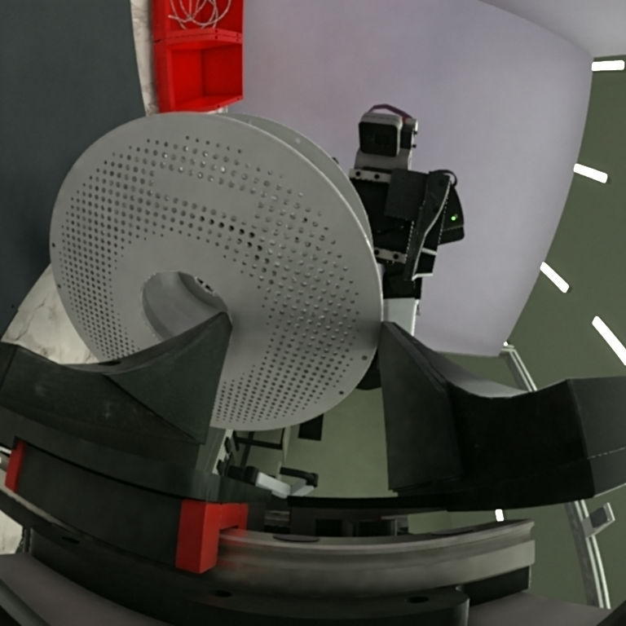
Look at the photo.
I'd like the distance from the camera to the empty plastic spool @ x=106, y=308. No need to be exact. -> 15 centimetres
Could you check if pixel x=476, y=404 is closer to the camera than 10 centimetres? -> yep
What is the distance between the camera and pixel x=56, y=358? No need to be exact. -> 24 centimetres
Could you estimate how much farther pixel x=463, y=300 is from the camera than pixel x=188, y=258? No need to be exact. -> 72 centimetres
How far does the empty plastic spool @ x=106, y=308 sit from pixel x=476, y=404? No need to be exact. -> 19 centimetres
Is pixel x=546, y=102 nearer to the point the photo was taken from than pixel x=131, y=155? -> nope
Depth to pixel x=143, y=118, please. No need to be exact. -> 9 centimetres
